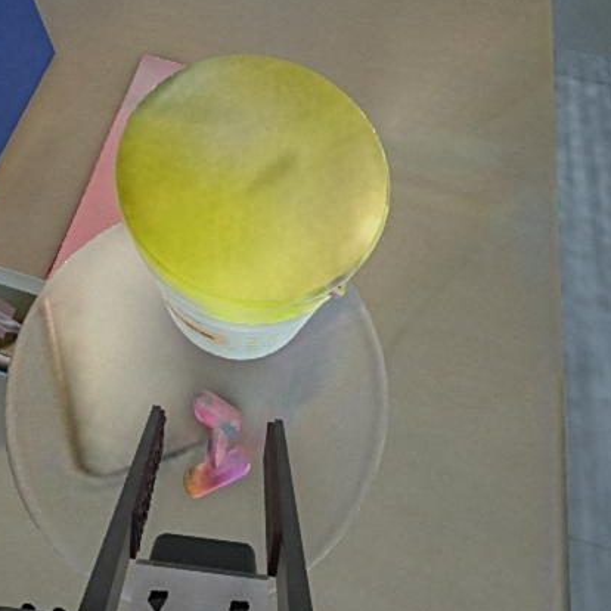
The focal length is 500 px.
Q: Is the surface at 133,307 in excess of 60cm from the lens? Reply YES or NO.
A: NO.
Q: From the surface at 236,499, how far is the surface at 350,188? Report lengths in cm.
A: Approx. 15.5cm.
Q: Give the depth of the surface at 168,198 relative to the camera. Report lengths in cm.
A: Approx. 13.4cm.
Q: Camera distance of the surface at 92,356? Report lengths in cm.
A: Approx. 23.7cm.
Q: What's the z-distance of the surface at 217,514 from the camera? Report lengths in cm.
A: Approx. 23.3cm.
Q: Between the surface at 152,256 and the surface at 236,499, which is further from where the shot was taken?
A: The surface at 236,499.
